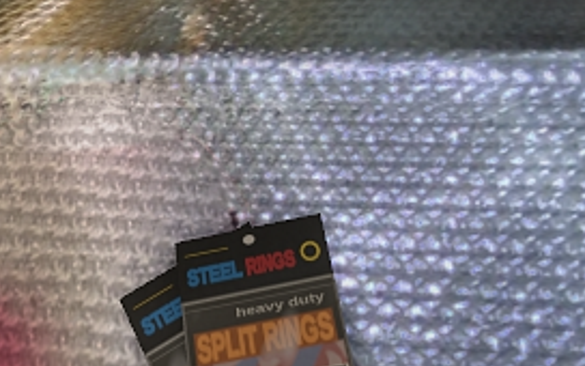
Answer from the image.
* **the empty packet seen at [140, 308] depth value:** 20.2 cm.
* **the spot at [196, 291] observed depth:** 20.0 cm.
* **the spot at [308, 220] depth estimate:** 20.7 cm.
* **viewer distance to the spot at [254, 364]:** 18.8 cm.
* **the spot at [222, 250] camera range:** 20.5 cm.
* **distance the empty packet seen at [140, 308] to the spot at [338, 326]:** 8.8 cm.
